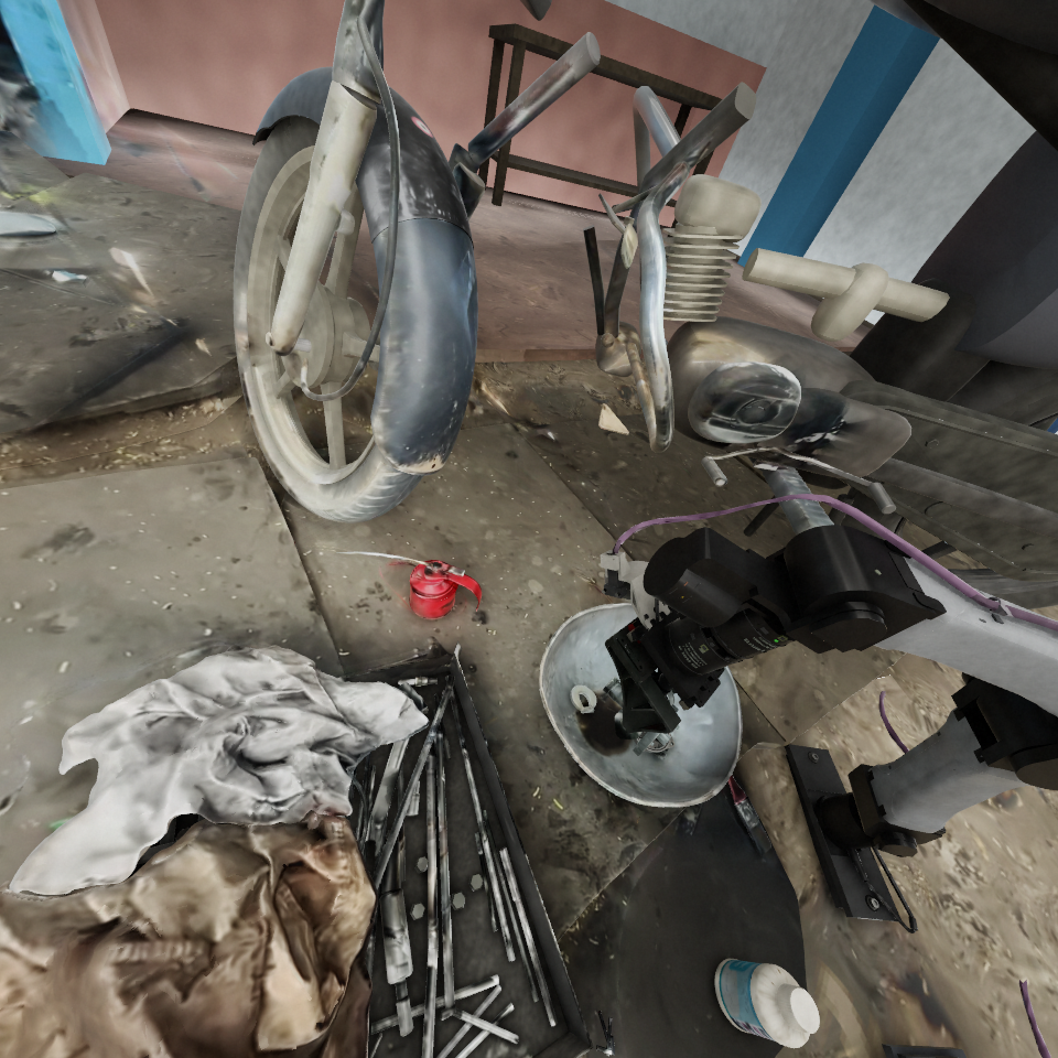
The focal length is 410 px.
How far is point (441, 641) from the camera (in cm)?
65.1
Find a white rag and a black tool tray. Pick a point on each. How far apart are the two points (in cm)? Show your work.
White rag: pixel (173, 738), depth: about 42.3 cm
Black tool tray: pixel (473, 938), depth: about 43.1 cm
Gap across the image: about 37.7 cm
Depth gap = 43.1 - 42.3 = 0.8 cm
Total distance = sqrt(gap across the image^2 + depth gap^2) = sqrt(37.7^2 + 0.8^2) = 37.7 cm
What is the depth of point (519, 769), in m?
0.553
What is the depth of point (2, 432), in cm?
66.4
